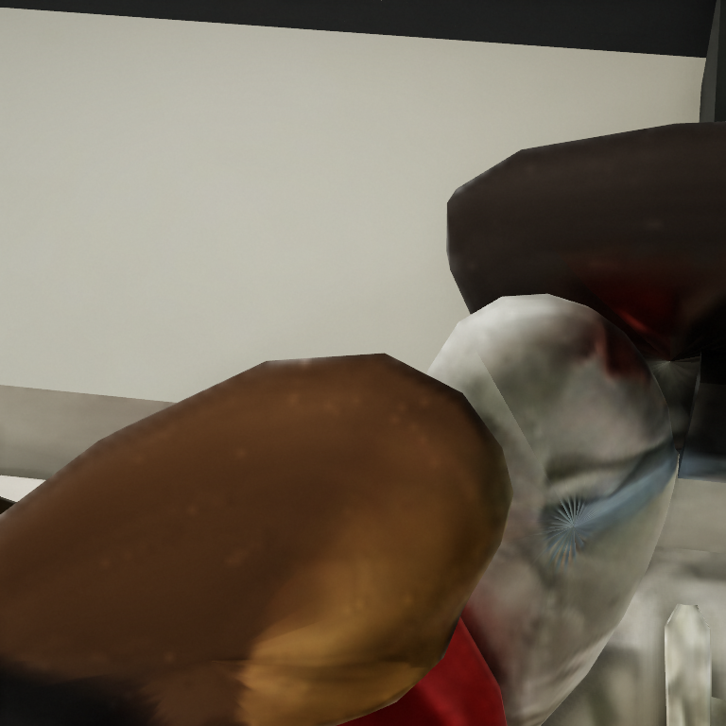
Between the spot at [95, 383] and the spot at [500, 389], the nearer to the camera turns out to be the spot at [500, 389].
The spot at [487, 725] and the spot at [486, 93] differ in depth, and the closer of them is the spot at [487, 725].
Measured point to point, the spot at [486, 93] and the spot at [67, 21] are 5 inches apart.
